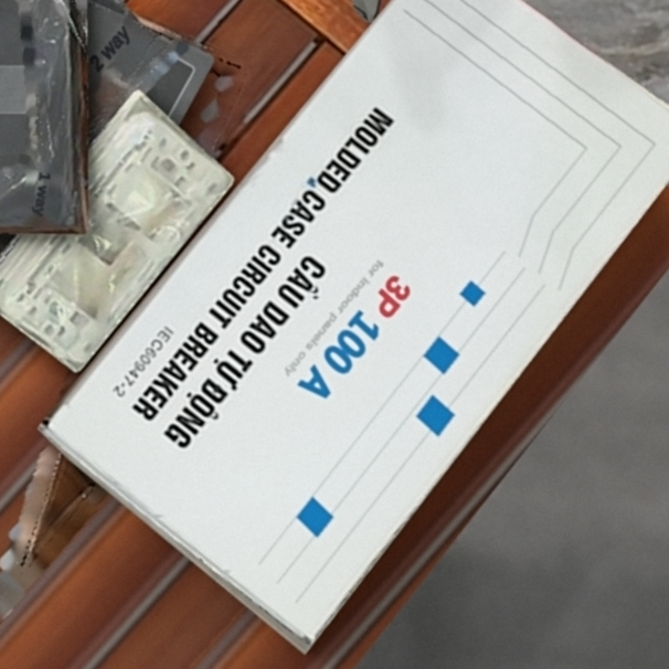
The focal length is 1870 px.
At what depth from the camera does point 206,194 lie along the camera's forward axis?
3.047ft

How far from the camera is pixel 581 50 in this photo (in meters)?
0.878

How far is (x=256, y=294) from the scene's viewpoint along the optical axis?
853 mm

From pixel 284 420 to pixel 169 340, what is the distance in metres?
0.063

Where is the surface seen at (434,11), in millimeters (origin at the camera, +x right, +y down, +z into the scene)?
(47, -151, 877)

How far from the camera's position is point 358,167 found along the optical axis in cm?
86.4

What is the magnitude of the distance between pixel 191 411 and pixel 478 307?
139 millimetres

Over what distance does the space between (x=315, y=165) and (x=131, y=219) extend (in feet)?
0.361

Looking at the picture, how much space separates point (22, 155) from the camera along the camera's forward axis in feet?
2.942

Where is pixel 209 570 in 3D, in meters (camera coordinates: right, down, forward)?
(-0.058, 0.109, 0.861)

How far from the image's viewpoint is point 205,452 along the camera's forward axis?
84.2cm

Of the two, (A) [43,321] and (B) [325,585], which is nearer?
(B) [325,585]

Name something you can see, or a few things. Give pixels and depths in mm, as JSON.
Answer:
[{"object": "grey packet", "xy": [22, 113], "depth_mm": 898}, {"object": "white switch packet", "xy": [72, 273], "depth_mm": 918}, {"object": "white circuit breaker box", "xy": [431, 136], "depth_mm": 868}]

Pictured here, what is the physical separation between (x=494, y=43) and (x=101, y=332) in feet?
0.781

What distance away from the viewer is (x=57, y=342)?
0.920 meters

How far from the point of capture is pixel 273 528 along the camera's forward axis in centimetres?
83.9
